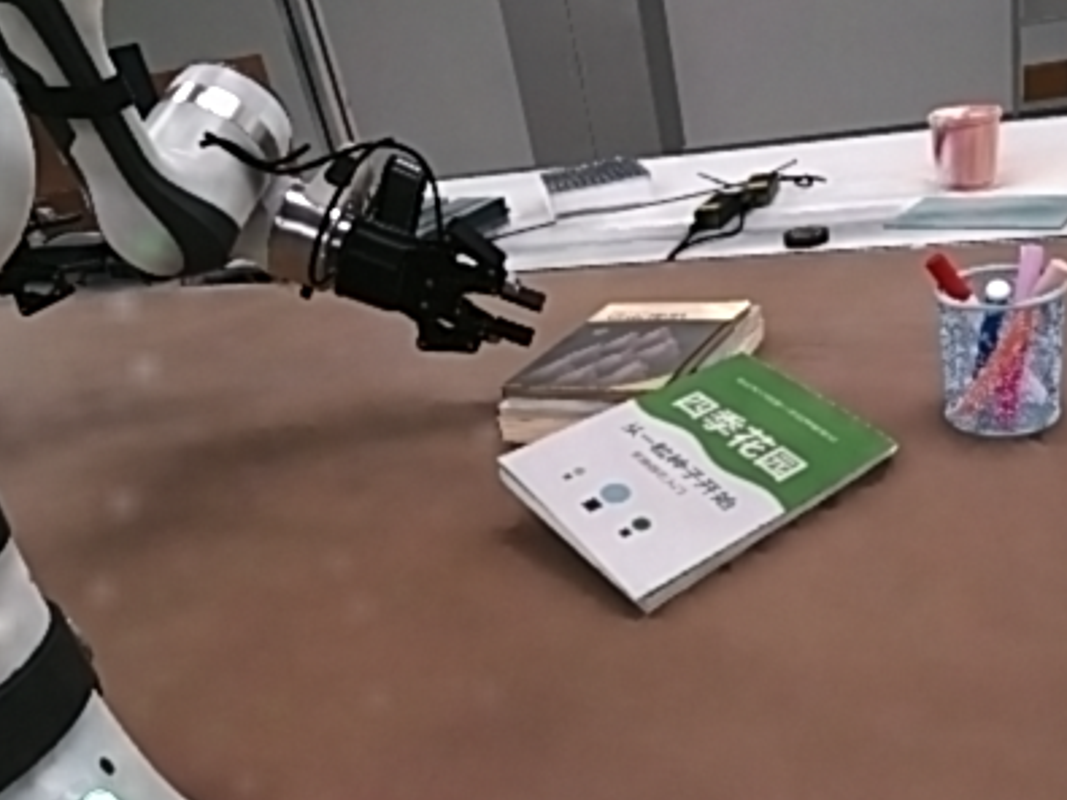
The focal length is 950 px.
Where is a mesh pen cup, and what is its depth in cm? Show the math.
Position in the image: (984, 425)
Edge pixels: (942, 361), (1060, 358)
Size in pixels = sqrt((1060 - 942)**2 + (361 - 358)**2) = 118 px
True size ~ 8.9 cm
Depth = focal length * true size / size in pixels = 950 * 8.9 / 118 = 71.7 cm
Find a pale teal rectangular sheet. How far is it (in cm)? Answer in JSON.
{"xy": [971, 217], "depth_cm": 121.4}
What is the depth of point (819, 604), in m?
0.559
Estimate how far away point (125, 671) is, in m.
0.621
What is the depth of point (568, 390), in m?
0.805
